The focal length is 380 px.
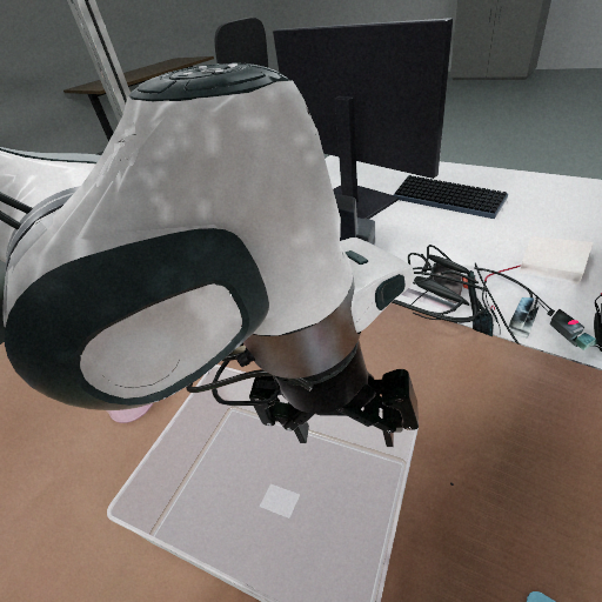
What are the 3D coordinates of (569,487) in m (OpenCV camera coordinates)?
(0.349, 0.242, 0.498)

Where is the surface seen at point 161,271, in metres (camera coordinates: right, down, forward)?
(-0.055, -0.012, 0.152)

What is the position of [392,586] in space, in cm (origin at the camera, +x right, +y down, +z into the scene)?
(10.6, 33.1, 44.5)

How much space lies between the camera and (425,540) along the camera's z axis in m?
0.476

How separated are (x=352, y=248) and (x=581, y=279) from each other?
0.737 m

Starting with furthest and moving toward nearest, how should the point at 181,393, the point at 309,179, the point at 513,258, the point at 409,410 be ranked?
the point at 513,258 → the point at 181,393 → the point at 409,410 → the point at 309,179

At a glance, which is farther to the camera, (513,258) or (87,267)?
(513,258)

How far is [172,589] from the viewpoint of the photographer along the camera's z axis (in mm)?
473

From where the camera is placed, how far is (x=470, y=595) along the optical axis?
42.9 cm

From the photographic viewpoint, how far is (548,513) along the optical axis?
480mm

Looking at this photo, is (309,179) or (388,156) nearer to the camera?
(309,179)

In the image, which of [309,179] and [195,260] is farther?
[309,179]

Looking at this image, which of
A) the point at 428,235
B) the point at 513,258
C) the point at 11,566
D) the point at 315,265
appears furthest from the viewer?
the point at 428,235

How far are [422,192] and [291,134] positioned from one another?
1.071 metres

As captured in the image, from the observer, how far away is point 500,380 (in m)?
0.634

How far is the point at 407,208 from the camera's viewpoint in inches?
44.14

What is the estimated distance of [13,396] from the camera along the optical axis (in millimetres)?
759

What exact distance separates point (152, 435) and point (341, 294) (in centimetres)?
55.0

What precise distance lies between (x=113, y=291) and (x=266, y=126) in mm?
89

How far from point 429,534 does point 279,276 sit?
451 millimetres

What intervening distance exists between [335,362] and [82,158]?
0.683 feet

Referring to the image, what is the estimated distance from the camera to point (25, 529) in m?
0.555

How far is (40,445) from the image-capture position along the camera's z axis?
66.3 cm
